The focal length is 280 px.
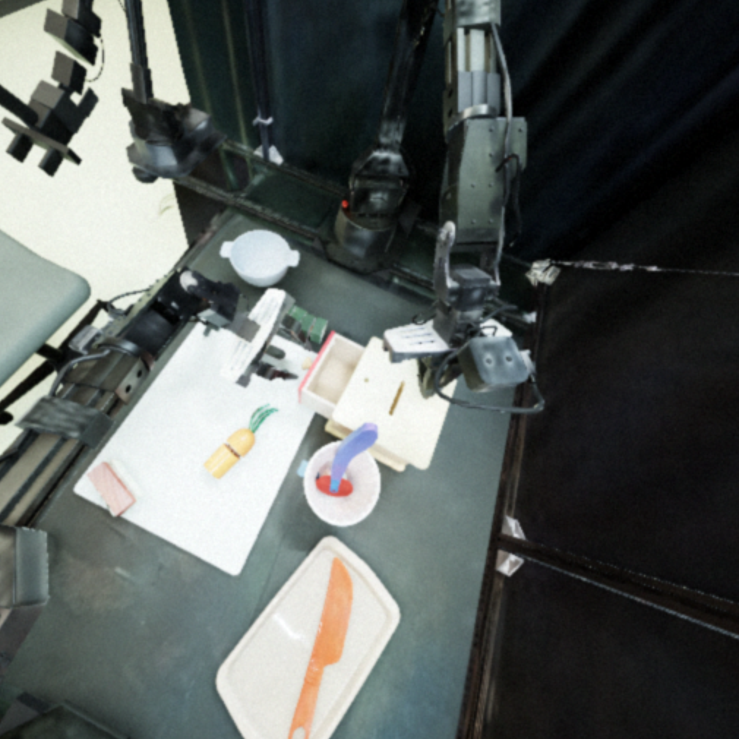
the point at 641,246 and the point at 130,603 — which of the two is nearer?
the point at 130,603

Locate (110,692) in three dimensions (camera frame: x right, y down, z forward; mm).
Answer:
(-326, 397, 325)

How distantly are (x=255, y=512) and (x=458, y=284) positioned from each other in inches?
16.76

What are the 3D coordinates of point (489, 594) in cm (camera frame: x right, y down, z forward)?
(16.1, 32.6, 46.5)

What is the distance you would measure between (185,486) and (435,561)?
40.6cm

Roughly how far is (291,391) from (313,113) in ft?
1.96

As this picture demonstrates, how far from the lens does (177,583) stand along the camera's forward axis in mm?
375

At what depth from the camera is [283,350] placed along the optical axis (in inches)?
20.67

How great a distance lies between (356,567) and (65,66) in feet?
2.96

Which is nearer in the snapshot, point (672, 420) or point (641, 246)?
point (672, 420)

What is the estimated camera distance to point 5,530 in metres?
0.14

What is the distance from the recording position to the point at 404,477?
507 millimetres

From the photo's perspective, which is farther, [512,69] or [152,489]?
[512,69]

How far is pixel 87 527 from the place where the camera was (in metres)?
0.36

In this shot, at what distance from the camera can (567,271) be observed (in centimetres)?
68.3

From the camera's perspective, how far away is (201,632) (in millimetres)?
367

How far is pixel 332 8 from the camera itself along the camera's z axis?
1.393 ft
